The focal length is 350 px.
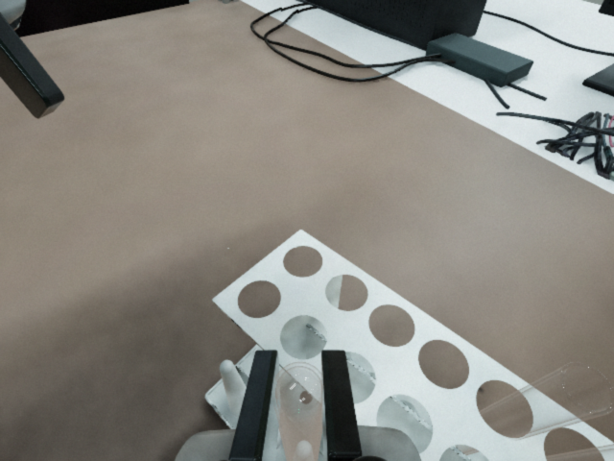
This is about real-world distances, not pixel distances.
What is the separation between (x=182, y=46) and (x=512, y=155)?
23.80 inches

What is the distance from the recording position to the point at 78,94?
1.767 ft

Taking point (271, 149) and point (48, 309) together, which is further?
point (271, 149)

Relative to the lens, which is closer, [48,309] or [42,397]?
[42,397]

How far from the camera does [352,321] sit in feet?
0.591

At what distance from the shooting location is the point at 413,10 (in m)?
0.644

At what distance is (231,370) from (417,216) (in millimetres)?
254

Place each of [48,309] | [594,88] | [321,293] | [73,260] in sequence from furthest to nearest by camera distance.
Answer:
[594,88]
[73,260]
[48,309]
[321,293]

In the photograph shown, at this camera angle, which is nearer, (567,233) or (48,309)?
(48,309)

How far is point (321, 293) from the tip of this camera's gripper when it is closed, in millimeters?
87

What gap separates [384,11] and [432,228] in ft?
1.817

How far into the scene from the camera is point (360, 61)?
632 mm

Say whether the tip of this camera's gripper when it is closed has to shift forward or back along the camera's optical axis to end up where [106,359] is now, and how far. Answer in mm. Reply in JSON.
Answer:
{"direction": "forward", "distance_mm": 157}

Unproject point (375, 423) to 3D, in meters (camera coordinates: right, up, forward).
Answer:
(0.029, -0.082, 0.148)

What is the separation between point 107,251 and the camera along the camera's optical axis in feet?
1.094

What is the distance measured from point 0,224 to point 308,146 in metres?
0.344

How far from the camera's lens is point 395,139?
1.513ft

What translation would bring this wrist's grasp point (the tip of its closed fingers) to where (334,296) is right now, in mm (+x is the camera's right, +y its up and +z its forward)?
(20, 4, 119)

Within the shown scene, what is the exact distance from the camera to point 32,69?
0.116 meters

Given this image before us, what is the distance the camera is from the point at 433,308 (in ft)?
0.964

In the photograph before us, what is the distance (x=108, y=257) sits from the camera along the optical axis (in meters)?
0.328

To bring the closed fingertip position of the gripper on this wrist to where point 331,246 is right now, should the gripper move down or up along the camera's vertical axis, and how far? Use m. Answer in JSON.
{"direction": "up", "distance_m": 0.031}

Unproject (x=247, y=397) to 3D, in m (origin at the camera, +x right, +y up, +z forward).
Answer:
(-0.015, -0.041, 0.085)

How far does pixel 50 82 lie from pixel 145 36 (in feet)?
2.333

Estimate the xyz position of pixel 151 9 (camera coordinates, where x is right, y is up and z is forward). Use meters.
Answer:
(-0.359, 0.510, 0.803)

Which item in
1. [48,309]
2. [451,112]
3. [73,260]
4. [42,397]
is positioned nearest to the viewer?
[42,397]

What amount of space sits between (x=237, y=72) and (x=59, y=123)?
0.910 ft
